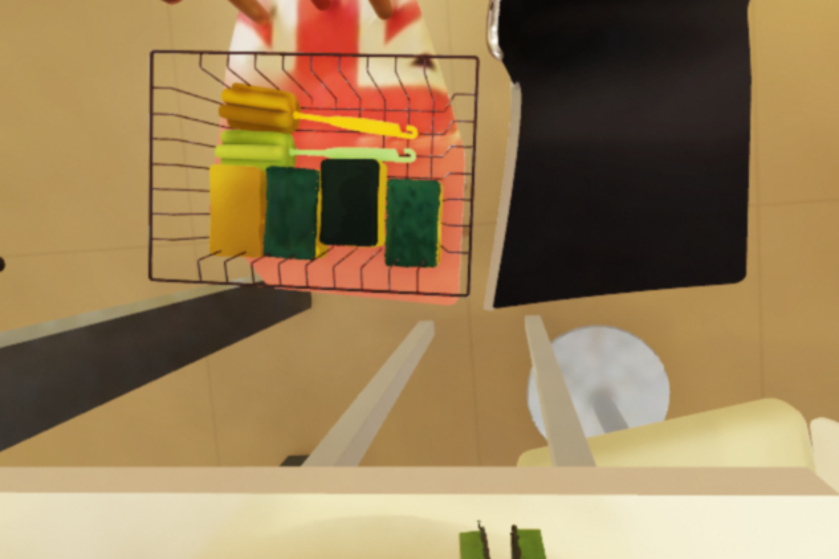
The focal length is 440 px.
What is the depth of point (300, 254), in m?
0.535
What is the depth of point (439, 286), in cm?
57.1
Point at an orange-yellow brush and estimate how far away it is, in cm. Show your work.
Location: (284, 106)
Edge pixels: (222, 103), (417, 136)
Size in the image = √((417 − 222)² + (136 − 103)²) = 198 px
Physical size ≈ 23.6 cm
Depth = focal length × physical size ÷ size in the image = 440 × 23.6 ÷ 198 = 52.4 cm
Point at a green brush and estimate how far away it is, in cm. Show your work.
Location: (256, 151)
Edge pixels: (214, 148), (414, 158)
Size in the image = √((414 − 214)² + (158 − 148)²) = 200 px
Physical size ≈ 23.5 cm
Depth = focal length × physical size ÷ size in the image = 440 × 23.5 ÷ 200 = 51.7 cm
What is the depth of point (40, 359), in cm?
53.5
